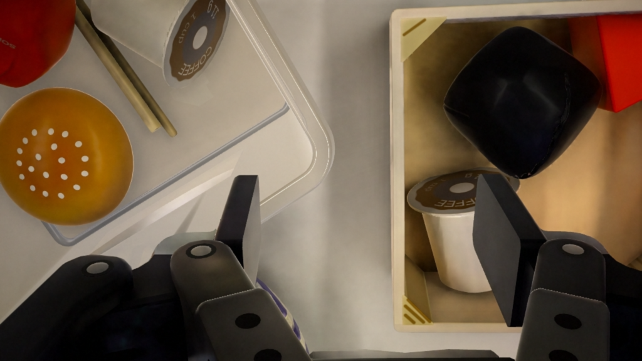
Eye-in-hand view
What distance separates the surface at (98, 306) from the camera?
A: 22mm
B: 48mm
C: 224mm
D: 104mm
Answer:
D: 104mm
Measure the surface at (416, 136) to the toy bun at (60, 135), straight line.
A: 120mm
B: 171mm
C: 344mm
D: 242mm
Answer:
B: 171mm
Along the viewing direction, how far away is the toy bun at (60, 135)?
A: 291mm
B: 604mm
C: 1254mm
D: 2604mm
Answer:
A: 291mm
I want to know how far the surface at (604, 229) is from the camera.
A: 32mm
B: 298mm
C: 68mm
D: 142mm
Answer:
B: 298mm
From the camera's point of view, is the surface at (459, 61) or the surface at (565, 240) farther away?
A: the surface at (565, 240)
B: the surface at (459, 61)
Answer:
B: the surface at (459, 61)
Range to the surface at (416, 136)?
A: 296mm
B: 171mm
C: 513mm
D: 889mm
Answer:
A: 296mm
